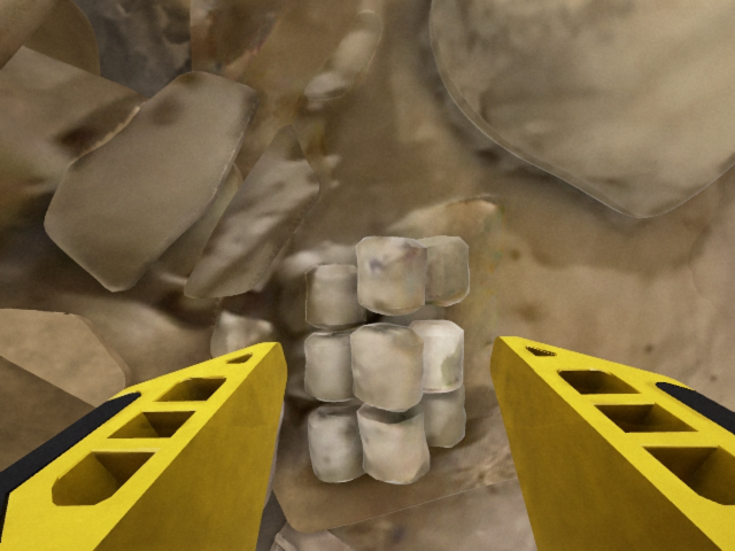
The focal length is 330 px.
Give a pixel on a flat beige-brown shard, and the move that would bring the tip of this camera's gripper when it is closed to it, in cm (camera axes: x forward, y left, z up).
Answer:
(173, 153), offset (8.9, 11.5, 9.2)

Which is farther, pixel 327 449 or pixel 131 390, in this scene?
pixel 327 449

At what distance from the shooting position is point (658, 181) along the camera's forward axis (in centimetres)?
22.3

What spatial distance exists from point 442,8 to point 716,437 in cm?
24.7

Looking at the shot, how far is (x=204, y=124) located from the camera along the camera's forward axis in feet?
0.63

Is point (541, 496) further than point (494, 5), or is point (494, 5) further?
point (494, 5)

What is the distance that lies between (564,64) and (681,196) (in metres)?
0.14

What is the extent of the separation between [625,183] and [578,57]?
102 millimetres

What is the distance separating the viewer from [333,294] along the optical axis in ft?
0.69

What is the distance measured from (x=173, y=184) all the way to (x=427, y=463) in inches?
8.80

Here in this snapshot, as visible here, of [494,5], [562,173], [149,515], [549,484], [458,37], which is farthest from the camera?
[562,173]

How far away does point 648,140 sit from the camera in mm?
199

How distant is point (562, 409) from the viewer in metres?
0.06

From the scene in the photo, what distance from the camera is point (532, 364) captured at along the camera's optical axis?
74 mm

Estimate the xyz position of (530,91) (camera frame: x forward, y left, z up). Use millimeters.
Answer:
(196, -97, 110)

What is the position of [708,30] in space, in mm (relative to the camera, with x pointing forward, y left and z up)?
(141, -145, 105)

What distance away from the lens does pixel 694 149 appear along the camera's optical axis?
20.2 cm

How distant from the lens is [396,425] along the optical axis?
194mm

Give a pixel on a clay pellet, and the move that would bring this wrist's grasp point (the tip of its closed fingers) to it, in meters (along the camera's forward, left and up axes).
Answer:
(381, 352), offset (0.088, -0.002, -0.020)
